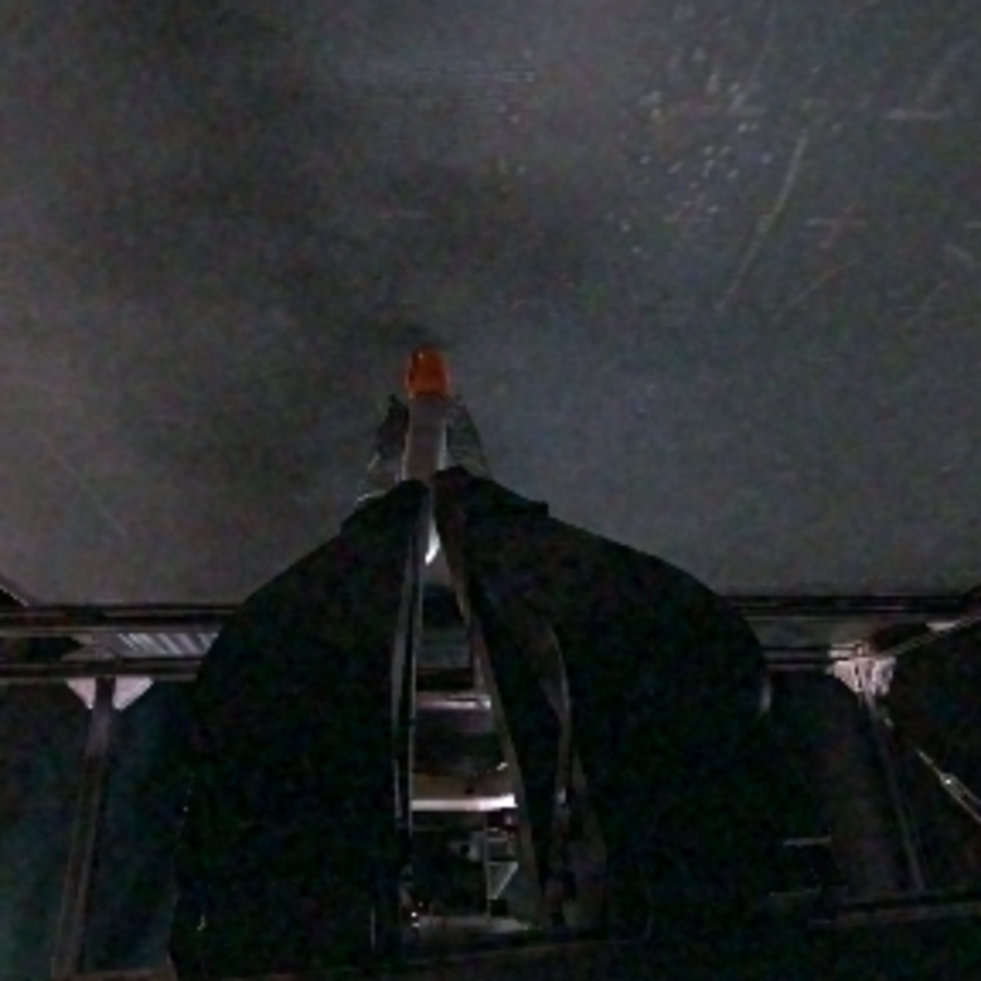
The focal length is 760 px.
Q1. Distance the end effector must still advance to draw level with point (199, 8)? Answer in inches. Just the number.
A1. 3.6

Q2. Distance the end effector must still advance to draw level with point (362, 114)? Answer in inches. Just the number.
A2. 4.1

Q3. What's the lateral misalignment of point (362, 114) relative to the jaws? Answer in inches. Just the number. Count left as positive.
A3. 0.4

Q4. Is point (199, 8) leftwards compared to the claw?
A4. yes

